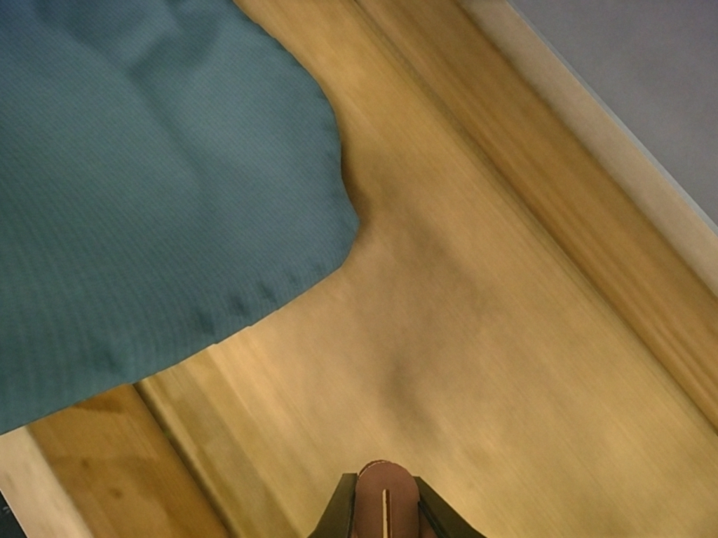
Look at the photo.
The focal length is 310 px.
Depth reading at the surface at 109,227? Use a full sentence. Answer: The range from the camera to the surface at 109,227 is 3.4 inches.
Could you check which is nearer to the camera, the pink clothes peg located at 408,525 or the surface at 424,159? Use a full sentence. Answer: Between the pink clothes peg located at 408,525 and the surface at 424,159, the lens is nearest to the pink clothes peg located at 408,525.
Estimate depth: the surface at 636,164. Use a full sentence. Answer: In camera coordinates, the surface at 636,164 has a depth of 4.2 inches.
